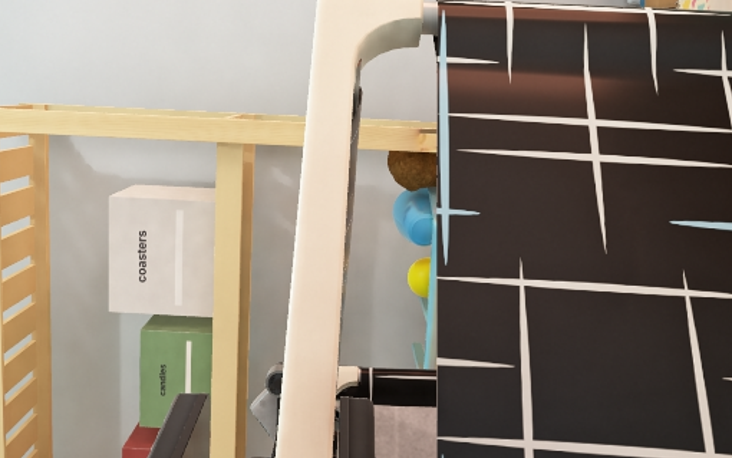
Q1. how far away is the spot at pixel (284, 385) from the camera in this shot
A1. 0.6 feet

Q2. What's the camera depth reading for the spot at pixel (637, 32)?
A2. 0.8 feet

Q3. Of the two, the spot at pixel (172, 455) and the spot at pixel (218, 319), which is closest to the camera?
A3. the spot at pixel (172, 455)

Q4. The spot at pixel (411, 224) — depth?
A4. 4.9 feet

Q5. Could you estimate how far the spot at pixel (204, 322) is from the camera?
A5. 5.5 feet

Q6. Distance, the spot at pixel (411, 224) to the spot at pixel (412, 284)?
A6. 0.4 feet

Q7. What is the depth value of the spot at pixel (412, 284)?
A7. 5.0 feet

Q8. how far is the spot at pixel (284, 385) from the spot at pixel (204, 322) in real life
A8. 5.0 feet

